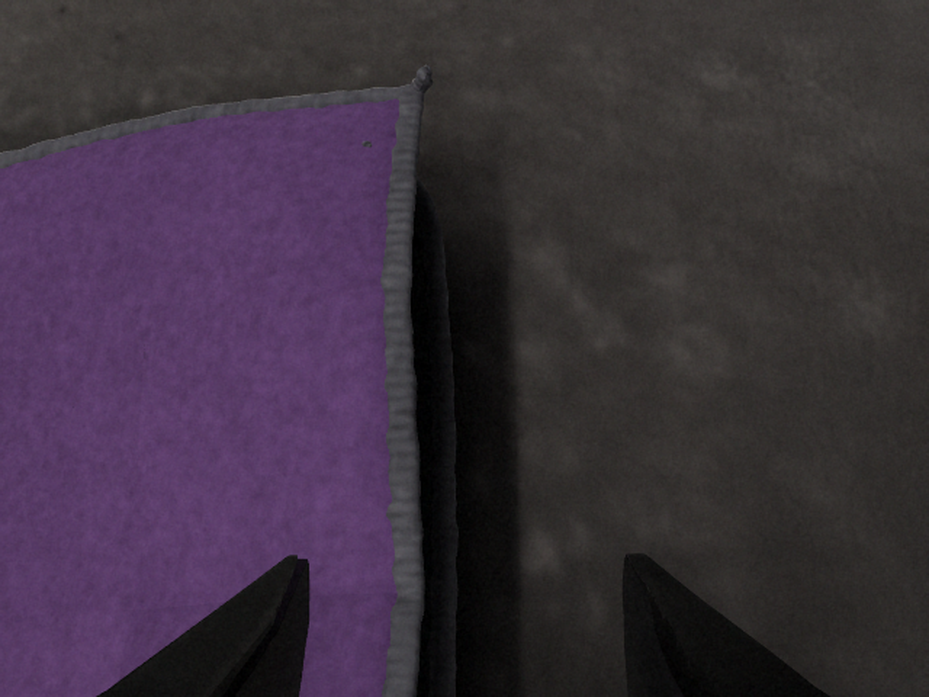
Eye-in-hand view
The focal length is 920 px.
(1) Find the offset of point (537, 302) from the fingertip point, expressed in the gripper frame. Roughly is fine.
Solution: I'd say 2 cm right, 1 cm up and 11 cm forward.
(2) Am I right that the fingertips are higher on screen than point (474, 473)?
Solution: No.
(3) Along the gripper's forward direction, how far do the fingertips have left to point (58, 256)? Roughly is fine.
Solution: 10 cm ahead.
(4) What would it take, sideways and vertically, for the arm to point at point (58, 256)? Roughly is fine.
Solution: Shift 9 cm left and 2 cm up.
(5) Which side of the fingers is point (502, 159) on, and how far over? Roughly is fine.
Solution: 1 cm right to line up with point (502, 159).
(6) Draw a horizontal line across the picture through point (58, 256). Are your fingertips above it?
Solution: No.
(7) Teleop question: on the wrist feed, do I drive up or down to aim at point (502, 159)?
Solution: Shift up, then it points at point (502, 159).
